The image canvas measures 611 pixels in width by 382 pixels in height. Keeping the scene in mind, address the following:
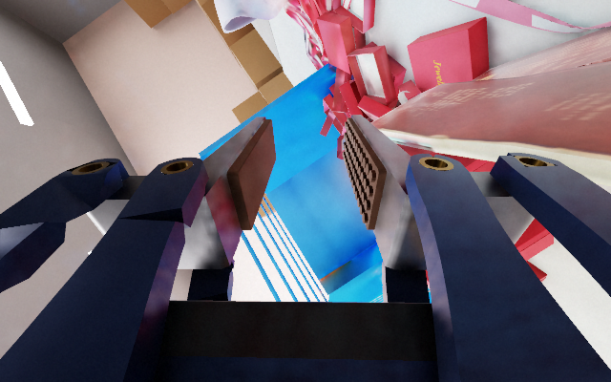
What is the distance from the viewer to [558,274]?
183mm

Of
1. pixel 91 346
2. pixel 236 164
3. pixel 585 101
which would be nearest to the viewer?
pixel 91 346

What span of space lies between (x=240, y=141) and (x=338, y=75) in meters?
0.464

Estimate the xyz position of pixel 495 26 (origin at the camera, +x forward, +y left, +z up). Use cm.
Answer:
(20.2, -18.6, 16.2)

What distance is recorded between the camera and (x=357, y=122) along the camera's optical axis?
83 millimetres

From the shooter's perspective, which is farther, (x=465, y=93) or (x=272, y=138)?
(x=465, y=93)

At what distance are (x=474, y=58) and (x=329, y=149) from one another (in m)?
0.683

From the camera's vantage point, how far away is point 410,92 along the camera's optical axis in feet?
0.963

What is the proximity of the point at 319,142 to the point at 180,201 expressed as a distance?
78.0cm

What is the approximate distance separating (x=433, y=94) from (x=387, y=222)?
17.0 centimetres

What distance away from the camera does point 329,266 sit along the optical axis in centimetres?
84.3

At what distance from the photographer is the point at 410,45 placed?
0.273 metres

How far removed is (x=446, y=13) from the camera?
23.4cm

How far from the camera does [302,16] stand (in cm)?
48.0

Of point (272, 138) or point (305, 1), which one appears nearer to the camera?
point (272, 138)

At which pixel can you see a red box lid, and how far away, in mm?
[336,29], 364 mm

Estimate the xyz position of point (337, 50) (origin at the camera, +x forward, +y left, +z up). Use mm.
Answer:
(404, -63, 278)

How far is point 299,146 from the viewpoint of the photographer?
72.5 cm

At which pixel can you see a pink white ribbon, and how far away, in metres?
(547, 23), 0.167 metres
